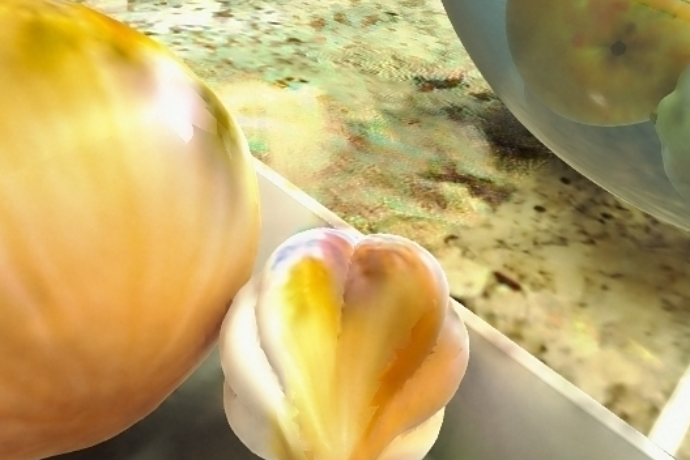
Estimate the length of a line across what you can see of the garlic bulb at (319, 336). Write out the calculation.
Actual size ~ 4.7 cm
Opposite edges: (245, 284), (441, 423)
Size in pixels = sqrt((441 - 245)**2 + (423 - 284)**2) = 240 px
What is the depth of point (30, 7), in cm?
9.4
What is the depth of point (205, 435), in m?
0.135
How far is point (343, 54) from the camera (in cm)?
30.1
